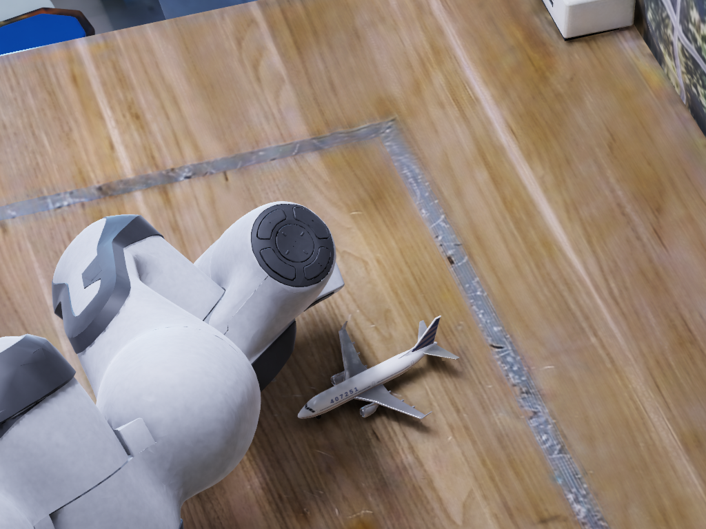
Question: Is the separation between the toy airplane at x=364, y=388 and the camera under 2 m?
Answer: No.

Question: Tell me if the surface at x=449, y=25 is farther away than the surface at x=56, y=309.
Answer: Yes.

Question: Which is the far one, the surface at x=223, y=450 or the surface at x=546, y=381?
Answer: The surface at x=546, y=381.

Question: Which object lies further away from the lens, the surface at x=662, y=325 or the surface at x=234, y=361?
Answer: The surface at x=662, y=325.

